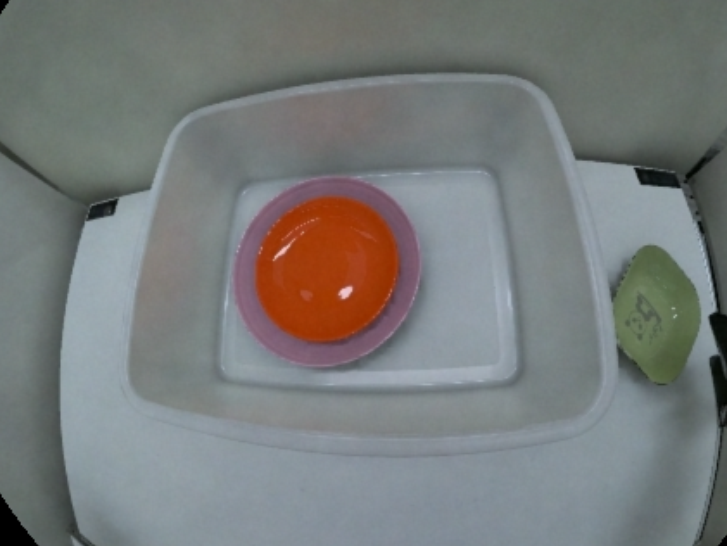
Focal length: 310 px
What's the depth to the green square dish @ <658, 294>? 26.1 cm.
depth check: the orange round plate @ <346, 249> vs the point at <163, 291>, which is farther The orange round plate @ <346, 249>.
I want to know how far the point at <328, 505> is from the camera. 26.7 cm.
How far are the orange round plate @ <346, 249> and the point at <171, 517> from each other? 44.7 cm.
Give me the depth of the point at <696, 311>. 21.7 cm.
